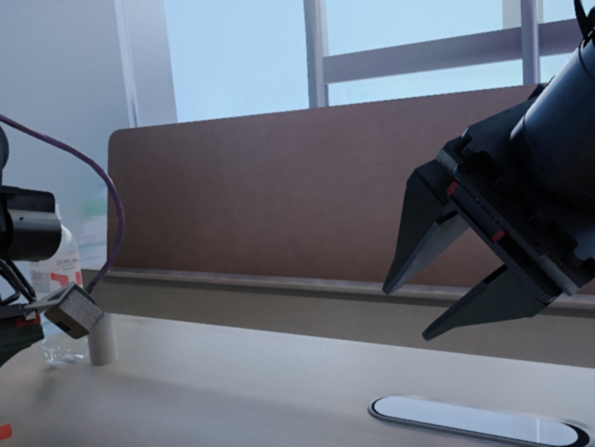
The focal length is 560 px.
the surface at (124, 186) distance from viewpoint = 28.7 inches
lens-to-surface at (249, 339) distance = 32.2 inches
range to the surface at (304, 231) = 24.1 inches
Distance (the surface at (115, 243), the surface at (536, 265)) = 17.1 inches
